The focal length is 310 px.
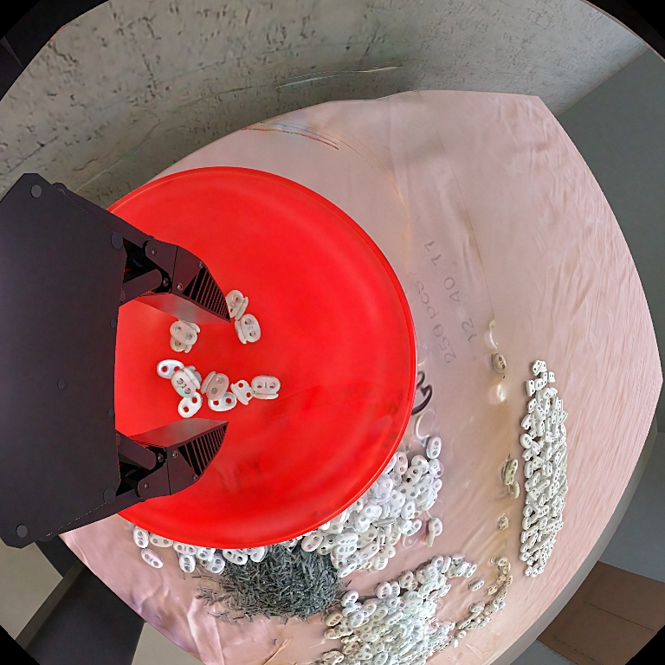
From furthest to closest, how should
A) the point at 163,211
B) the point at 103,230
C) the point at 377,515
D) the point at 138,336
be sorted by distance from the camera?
the point at 377,515 > the point at 138,336 > the point at 163,211 > the point at 103,230

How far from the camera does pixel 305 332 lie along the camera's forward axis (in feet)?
0.826

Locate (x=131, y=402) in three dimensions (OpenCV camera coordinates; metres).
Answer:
(-0.156, 0.054, 0.197)

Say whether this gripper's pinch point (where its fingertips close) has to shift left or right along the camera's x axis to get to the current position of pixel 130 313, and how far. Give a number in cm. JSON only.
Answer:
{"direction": "left", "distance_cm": 8.7}

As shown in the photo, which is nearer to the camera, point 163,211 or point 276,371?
point 163,211

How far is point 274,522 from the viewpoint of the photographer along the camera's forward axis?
0.172 metres

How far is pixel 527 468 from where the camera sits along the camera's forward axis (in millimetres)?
308

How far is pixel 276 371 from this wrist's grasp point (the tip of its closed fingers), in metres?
0.072

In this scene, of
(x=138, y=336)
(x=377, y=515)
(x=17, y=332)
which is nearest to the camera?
(x=17, y=332)

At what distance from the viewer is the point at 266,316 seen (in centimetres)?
24.9

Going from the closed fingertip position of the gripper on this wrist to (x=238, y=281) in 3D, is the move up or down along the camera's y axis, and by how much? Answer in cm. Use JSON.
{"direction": "up", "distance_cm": 6.6}

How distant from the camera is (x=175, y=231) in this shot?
206 mm

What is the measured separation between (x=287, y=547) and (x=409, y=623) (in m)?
0.195

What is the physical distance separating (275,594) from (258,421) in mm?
164

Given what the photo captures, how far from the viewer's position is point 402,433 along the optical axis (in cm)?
18.7

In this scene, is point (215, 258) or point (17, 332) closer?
point (17, 332)

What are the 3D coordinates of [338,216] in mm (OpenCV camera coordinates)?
(4, -79, 197)

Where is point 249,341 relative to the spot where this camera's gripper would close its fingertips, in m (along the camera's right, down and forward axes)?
(0.007, -0.017, 0.059)

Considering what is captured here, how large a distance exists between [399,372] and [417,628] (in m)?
0.332

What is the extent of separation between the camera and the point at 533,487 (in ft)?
1.002

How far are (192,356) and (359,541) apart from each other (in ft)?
0.750

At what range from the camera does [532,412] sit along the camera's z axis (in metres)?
0.322

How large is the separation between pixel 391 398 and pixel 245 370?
0.384 feet

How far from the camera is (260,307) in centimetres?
24.8

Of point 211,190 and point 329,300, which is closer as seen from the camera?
point 211,190

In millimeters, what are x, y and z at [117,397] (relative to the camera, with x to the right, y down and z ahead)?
(-164, 50, 189)

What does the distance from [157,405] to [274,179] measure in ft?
0.630
